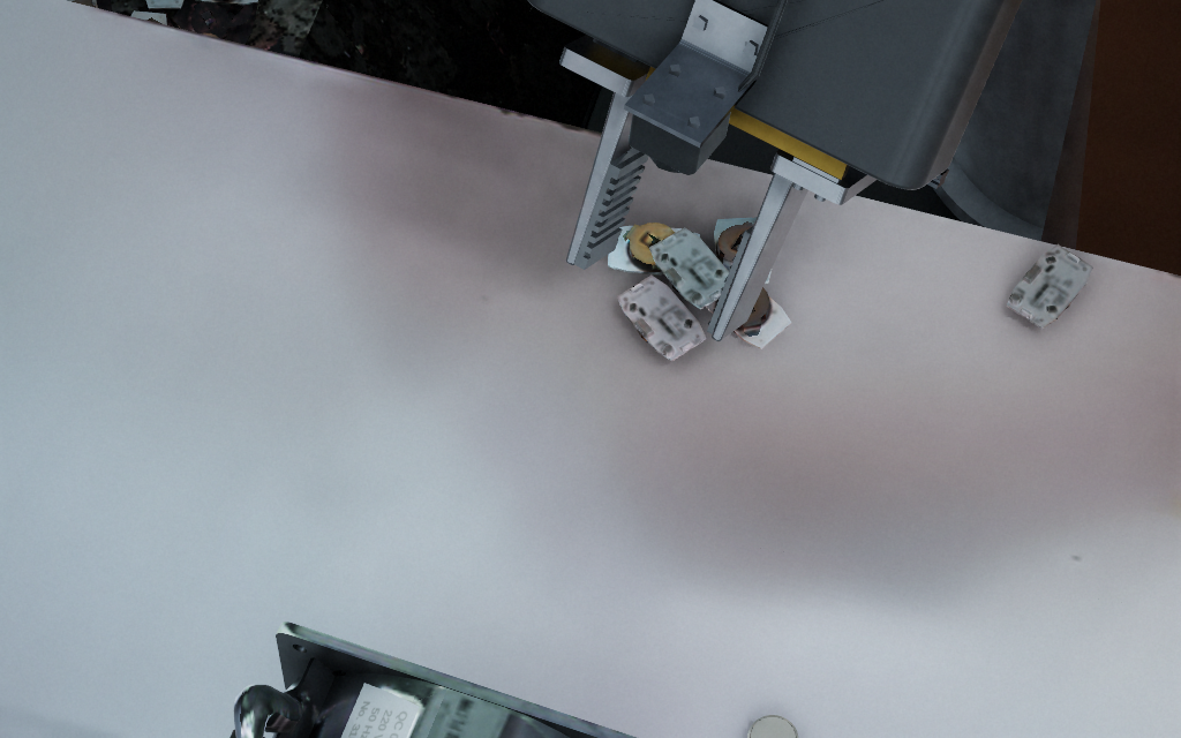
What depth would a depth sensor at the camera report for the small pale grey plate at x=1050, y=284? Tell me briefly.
Around 111.4 cm.
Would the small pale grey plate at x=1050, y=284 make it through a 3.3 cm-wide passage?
yes
